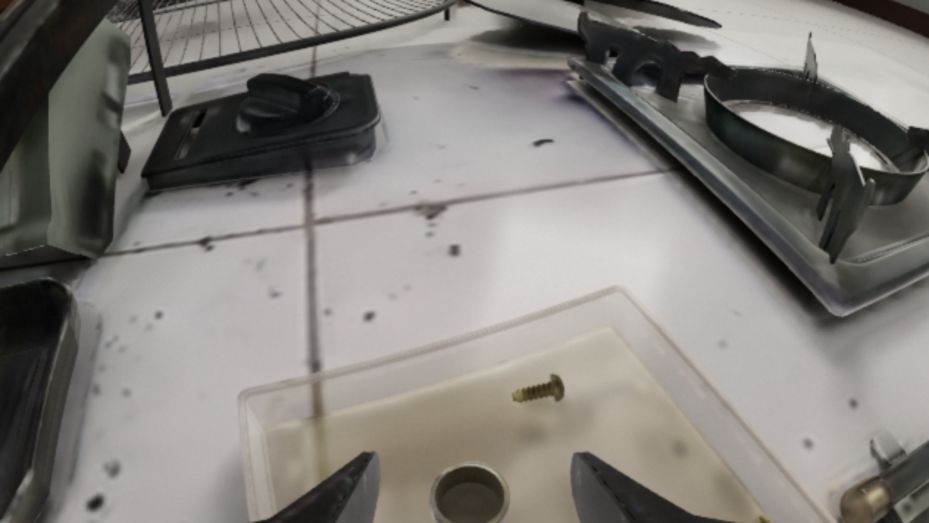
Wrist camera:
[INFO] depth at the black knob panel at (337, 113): 195 millimetres.
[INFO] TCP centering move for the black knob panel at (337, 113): Left: 54 millimetres, up: 78 millimetres.
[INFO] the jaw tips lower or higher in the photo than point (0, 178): Lower.
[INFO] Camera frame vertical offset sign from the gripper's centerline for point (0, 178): Up.
